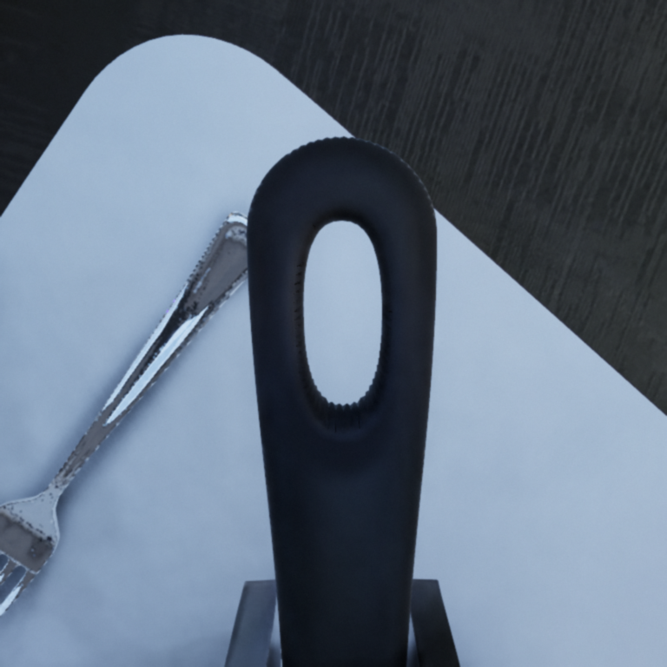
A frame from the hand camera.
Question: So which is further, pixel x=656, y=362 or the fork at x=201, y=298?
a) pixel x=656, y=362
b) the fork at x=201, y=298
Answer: a) pixel x=656, y=362

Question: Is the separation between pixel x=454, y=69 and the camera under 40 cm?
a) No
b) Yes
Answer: a) No

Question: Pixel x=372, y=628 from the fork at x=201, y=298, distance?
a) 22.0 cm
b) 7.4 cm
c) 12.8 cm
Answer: c) 12.8 cm

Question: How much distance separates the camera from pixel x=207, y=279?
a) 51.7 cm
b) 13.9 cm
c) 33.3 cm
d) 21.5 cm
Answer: d) 21.5 cm

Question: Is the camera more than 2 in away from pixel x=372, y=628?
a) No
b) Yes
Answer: b) Yes

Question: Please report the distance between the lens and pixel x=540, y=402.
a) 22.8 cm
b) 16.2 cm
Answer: a) 22.8 cm

